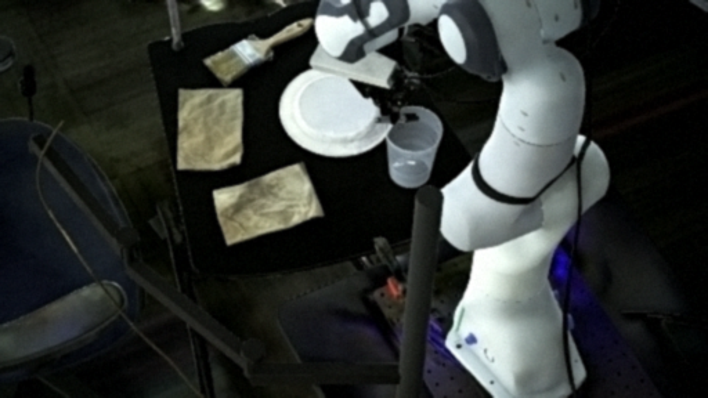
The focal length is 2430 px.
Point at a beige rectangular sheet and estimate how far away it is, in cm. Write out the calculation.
Position in the image: (216, 125)
Edges: (178, 129), (241, 129)
Span in the image = 241 - 178 = 63 px
Actual span: about 10.3 cm
Distance = focal length * actual span / span in the image = 2430 * 10.3 / 63 = 397.3 cm
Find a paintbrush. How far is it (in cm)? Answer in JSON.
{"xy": [224, 64], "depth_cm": 403.4}
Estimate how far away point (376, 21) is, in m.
3.331
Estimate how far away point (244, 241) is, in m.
3.845
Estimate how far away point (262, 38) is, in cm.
409.1
